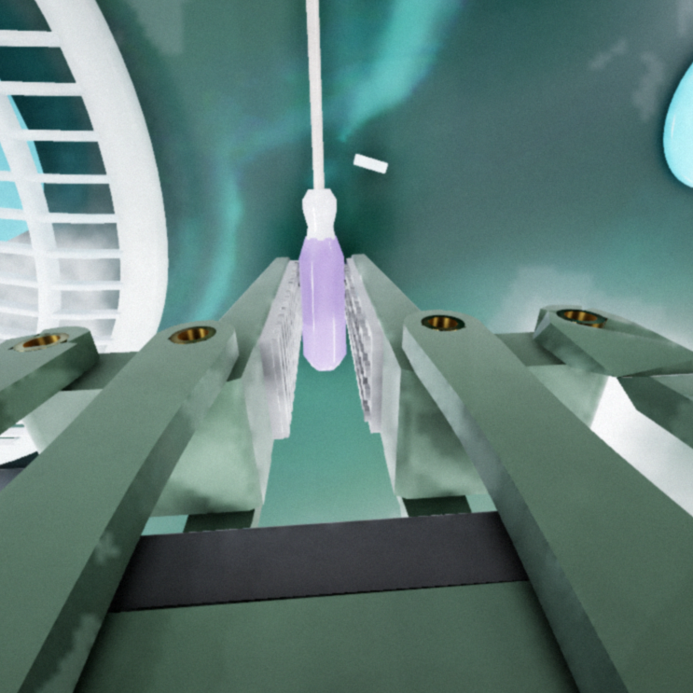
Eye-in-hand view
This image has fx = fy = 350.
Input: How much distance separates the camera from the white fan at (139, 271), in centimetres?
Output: 11.2
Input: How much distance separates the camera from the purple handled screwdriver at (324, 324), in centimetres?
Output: 12.0
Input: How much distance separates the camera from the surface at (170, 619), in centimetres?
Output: 2.0
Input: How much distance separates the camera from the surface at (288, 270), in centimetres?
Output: 10.4
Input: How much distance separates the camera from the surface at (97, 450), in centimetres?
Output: 2.7
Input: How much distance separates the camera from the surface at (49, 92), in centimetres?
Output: 8.5
